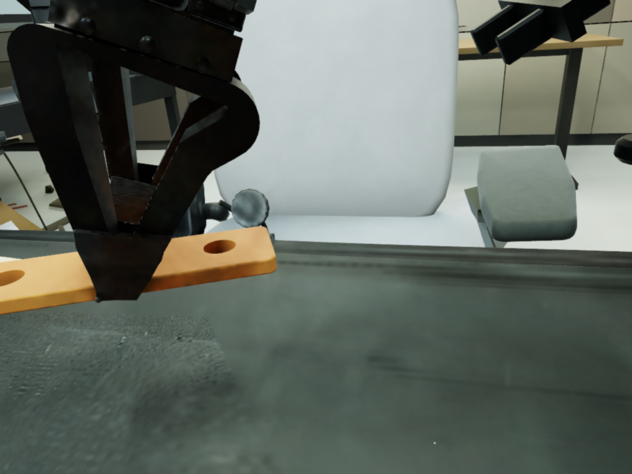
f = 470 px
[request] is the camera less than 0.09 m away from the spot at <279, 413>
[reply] No.
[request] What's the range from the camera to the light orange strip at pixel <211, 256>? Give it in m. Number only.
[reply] 0.163
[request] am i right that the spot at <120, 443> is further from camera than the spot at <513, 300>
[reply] No.
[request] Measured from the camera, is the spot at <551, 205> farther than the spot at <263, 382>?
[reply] Yes.
